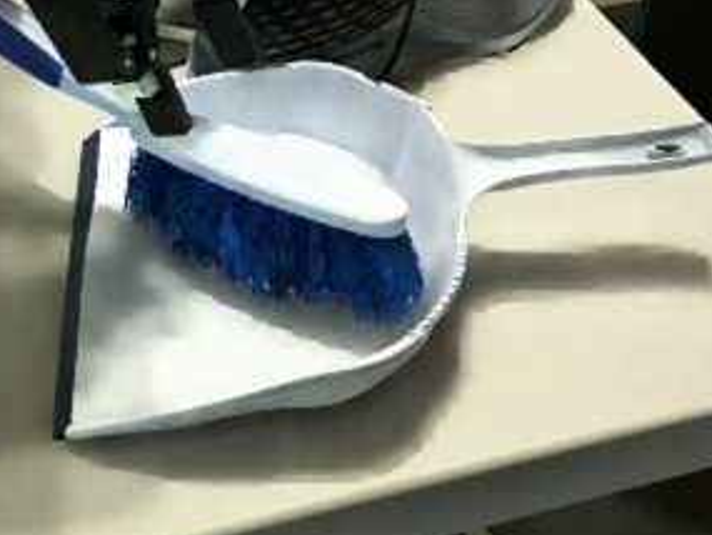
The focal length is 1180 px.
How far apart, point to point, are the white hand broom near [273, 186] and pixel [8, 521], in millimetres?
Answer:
About 190 millimetres, straight-line.
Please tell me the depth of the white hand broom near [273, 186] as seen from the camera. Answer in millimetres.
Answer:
It's 560 millimetres away.
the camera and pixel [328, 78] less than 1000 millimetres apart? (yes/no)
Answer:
Yes
